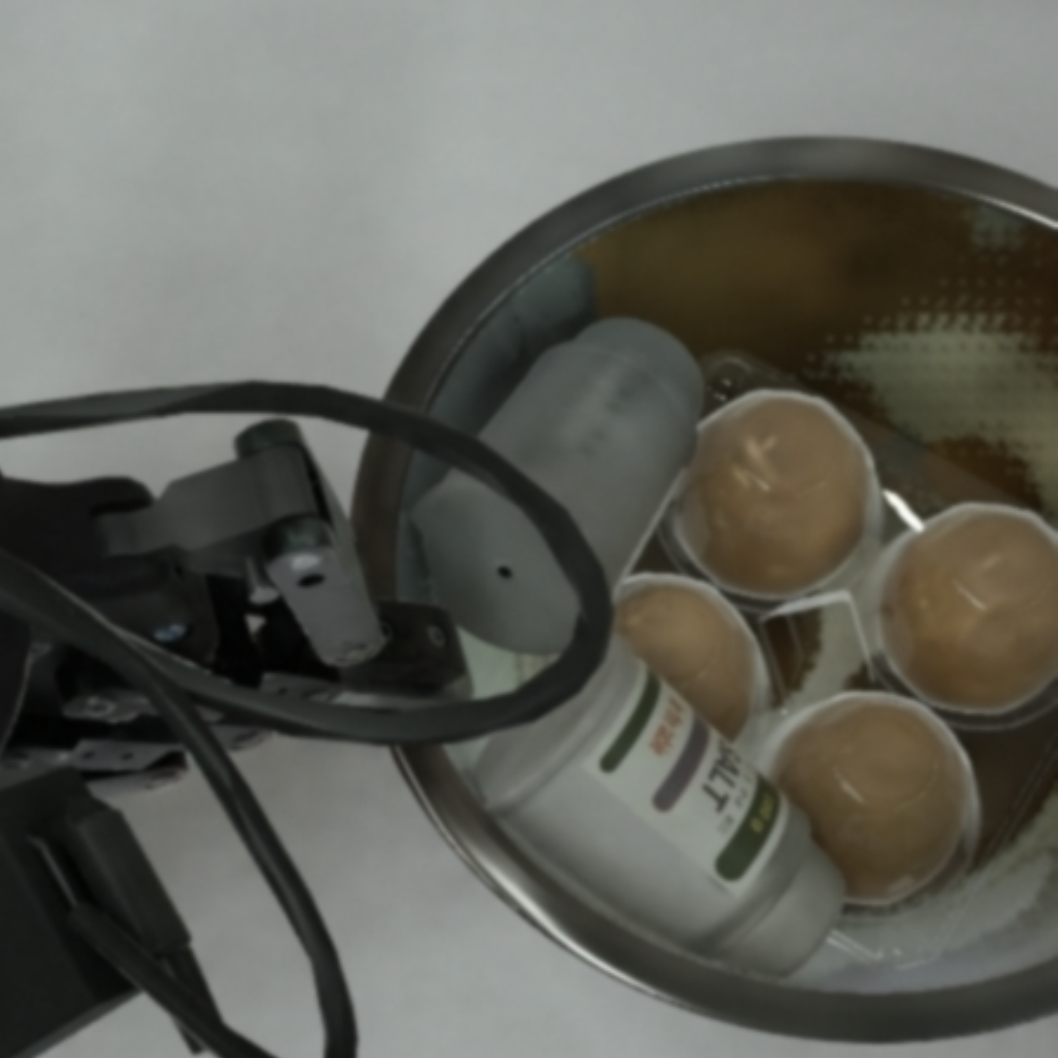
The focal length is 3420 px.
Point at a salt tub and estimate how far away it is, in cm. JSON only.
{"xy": [655, 797], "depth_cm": 64.7}
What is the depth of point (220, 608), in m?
0.617
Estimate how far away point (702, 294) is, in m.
0.725
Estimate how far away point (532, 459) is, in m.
0.672
